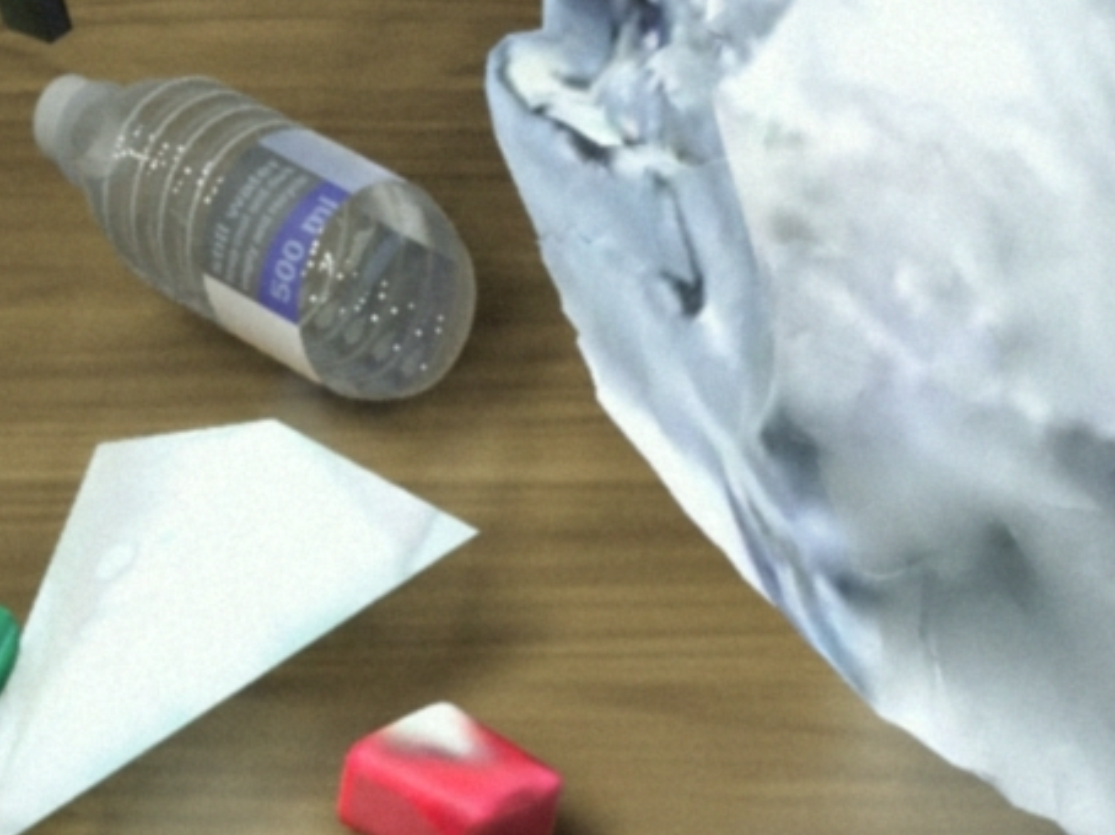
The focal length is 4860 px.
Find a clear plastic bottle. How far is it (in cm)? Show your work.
Position in the image: (271, 273)
Endpoints: (200, 311), (305, 128)
Size in the image = √((305 - 200)² + (311 - 128)²) = 211 px
Actual size ≈ 5.6 cm
Depth = focal length × actual size / size in the image = 4860 × 5.6 / 211 = 129.0 cm
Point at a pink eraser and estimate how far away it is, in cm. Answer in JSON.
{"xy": [423, 787], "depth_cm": 114.6}
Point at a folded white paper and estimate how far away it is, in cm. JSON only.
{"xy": [168, 566], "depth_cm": 116.9}
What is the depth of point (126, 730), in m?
1.150
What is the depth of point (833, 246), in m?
1.005
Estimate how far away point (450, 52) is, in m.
1.408
